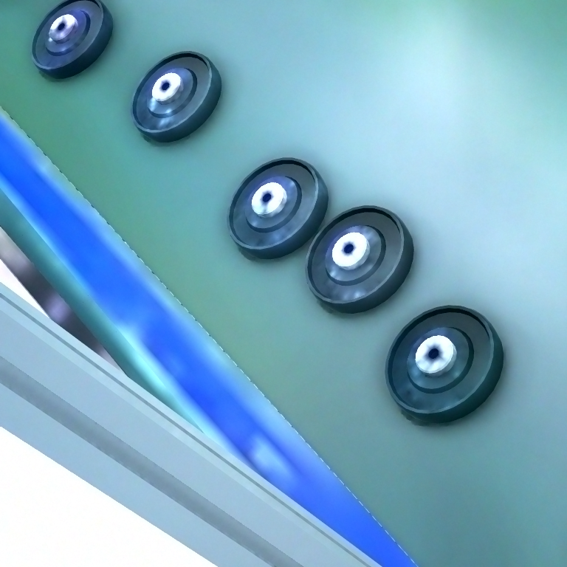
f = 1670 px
[request] How far from the camera would you say the black round disc seen at (170, 117) is (centimetres)? Return JSON.
[reply] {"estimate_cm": 126.5}
[request] Can you tell how far the spot at (469, 158) is from the camera (centimetres)? Return JSON.
[reply] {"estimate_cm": 111.3}
[request] Could you estimate how far the spot at (537, 206) is from the camera (centimetres)? Return JSON.
[reply] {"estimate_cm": 106.5}
[request] Can you tell how far the spot at (331, 4) is from the camera (centimetres)? Return JSON.
[reply] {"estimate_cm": 125.3}
[request] Given the spot at (382, 159) and the spot at (444, 500), return the one closer to the camera. Return JSON.
[reply] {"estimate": "spot at (444, 500)"}
[request] How far is the spot at (444, 500) to the black round disc seen at (170, 117) (centimetres)? Return JSON.
[reply] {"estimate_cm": 41.2}
[request] What distance is the spot at (467, 452) from the camera at (centimetres)? Return JSON.
[reply] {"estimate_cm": 100.4}
[request] Tell me the distance between the camera and the spot at (348, 266). Use centimetres. Return JSON.
[reply] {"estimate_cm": 109.5}
